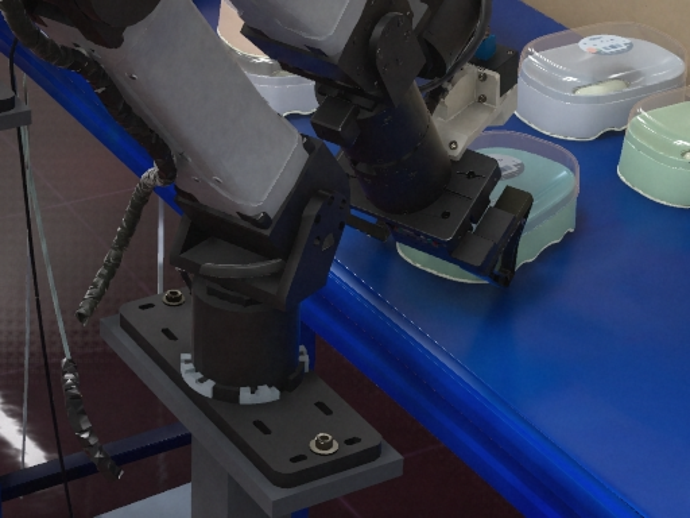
Q: how far the green soap dish near (526, 248) from the point at (54, 466)
I need it in metres. A rough figure will do.
A: ~1.0 m
Q: Is the green soap dish near (526, 248) in excess of 3 m from the lens?
A: Nope
Q: Distance of the point at (204, 248) from the lens? I need it in metres. A rough figure will do.
A: ~1.1 m
Q: Could you tell me how far apart the point at (236, 227) and the point at (86, 146) really are? I need it in metres. A rough figure will do.
A: ~2.1 m
Q: What's the range from the camera to the point at (654, 273)? I need it in metres. A rough figure will do.
A: ~1.3 m
Q: So how far away from us is the point at (236, 227) in this picture? I need it in metres. A rough figure will do.
A: ~1.1 m
